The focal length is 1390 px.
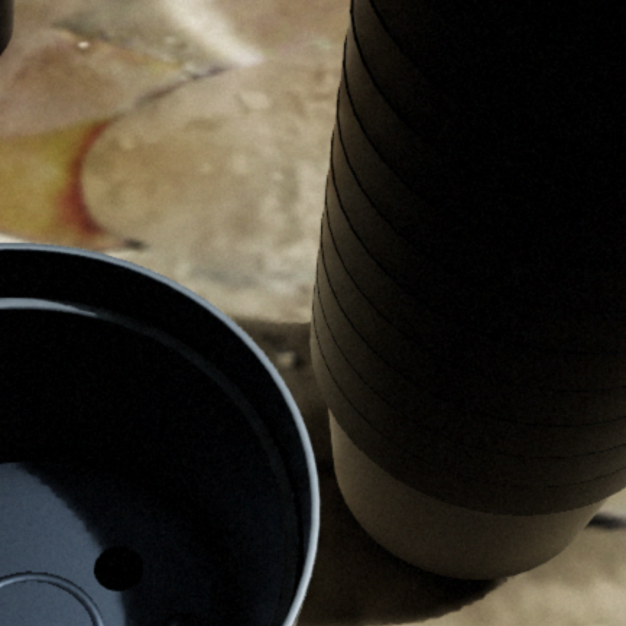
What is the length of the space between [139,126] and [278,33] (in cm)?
10.2

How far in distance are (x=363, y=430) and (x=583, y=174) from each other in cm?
16.2

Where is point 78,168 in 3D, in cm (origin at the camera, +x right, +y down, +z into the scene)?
(-11.6, -7.2, 69.2)

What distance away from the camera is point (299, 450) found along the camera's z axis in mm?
331

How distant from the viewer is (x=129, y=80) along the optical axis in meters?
0.73

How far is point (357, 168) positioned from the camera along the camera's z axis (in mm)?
397

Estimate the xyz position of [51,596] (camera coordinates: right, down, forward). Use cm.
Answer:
(-7.3, 7.9, 38.7)

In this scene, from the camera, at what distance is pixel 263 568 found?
355mm

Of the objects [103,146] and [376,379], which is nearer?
[376,379]

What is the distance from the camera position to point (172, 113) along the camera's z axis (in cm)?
71.8

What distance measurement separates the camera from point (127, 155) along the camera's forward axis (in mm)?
699

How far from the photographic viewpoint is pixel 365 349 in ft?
1.44

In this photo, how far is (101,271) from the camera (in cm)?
35.5

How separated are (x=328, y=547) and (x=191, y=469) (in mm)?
182

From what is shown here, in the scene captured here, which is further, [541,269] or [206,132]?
[206,132]

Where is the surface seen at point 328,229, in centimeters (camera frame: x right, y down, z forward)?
(0.5, -2.6, 43.9)

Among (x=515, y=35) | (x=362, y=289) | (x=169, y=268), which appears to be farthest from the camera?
(x=169, y=268)

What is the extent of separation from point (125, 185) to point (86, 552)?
1.045 feet

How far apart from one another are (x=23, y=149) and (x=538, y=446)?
0.36 m

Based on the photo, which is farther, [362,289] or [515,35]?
[362,289]

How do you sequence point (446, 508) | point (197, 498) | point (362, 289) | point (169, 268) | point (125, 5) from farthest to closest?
point (125, 5)
point (169, 268)
point (446, 508)
point (362, 289)
point (197, 498)

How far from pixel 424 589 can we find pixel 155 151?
275 mm

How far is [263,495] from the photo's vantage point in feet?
1.16
